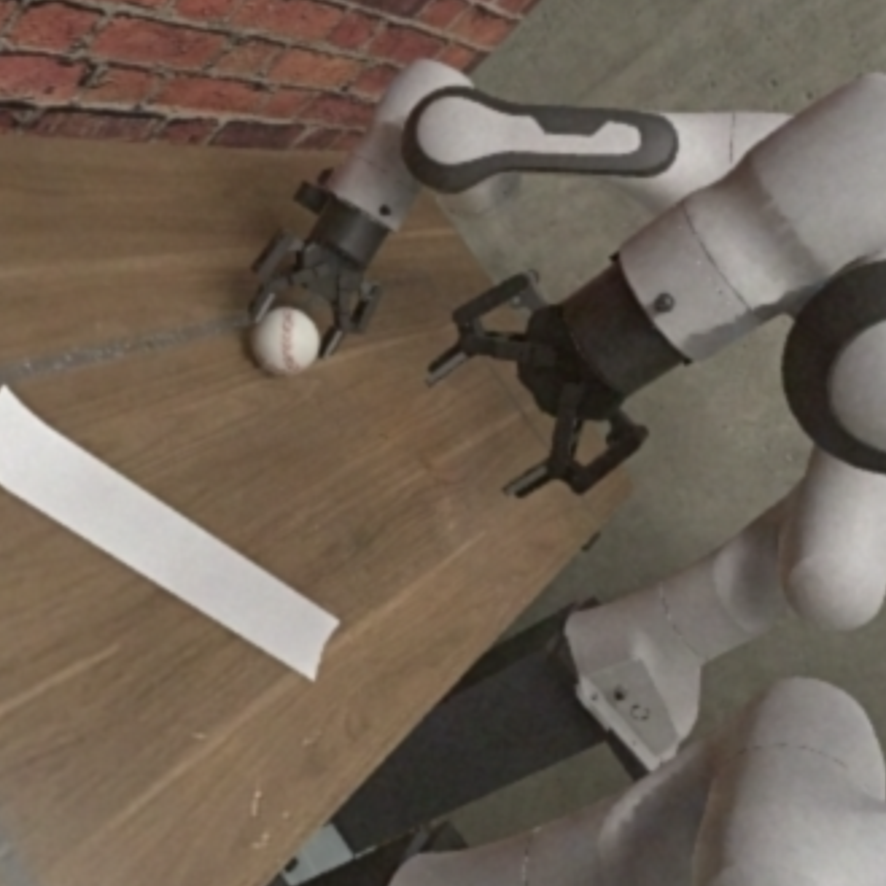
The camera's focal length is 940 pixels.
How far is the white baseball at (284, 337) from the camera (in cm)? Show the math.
Actual size: about 7.2 cm
Endpoints: (284, 307), (284, 373)
Size in the image = 373 - 307 = 66 px
Depth = focal length * actual size / size in the image = 940 * 7.2 / 66 = 102.5 cm
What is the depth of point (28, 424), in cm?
78.2
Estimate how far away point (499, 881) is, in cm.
71.6
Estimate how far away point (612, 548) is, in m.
1.727
